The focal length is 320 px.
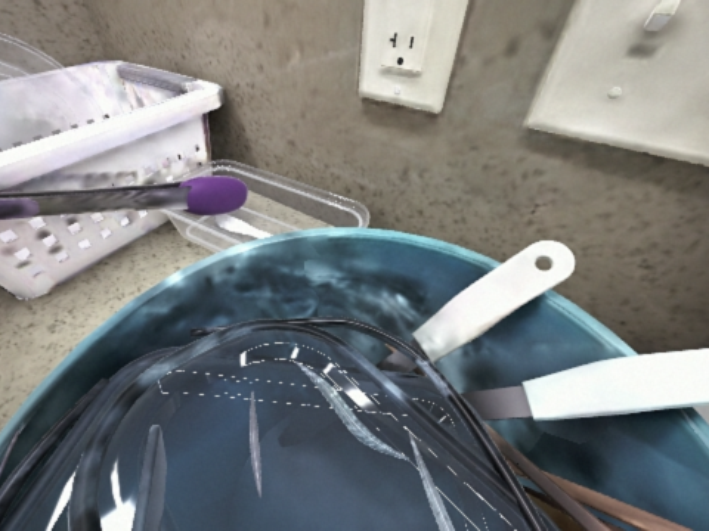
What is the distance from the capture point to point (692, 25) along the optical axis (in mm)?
163

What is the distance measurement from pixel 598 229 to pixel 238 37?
348 mm

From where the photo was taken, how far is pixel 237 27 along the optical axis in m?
0.290

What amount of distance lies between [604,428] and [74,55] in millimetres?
643

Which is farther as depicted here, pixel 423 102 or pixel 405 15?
pixel 423 102

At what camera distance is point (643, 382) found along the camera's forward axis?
0.133 meters

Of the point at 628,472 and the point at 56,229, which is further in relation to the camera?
the point at 56,229

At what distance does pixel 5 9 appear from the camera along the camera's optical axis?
12.78 inches

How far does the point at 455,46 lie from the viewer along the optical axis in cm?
21.4

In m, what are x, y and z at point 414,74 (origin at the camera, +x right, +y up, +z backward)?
(0.041, 0.138, -0.233)

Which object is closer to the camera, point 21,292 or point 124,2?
point 21,292

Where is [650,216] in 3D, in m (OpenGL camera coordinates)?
(0.189, 0.032, -0.221)

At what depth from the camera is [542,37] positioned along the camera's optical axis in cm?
19.5

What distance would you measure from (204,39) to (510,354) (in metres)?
0.397

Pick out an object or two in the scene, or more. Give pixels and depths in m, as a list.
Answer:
- white handled utensil (477, 306): 0.173 m
- chopstick (547, 483): 0.129 m
- white handled knife (635, 382): 0.134 m

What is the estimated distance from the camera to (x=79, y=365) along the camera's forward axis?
0.403ft

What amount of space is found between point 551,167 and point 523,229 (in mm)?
53

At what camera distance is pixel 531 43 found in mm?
199
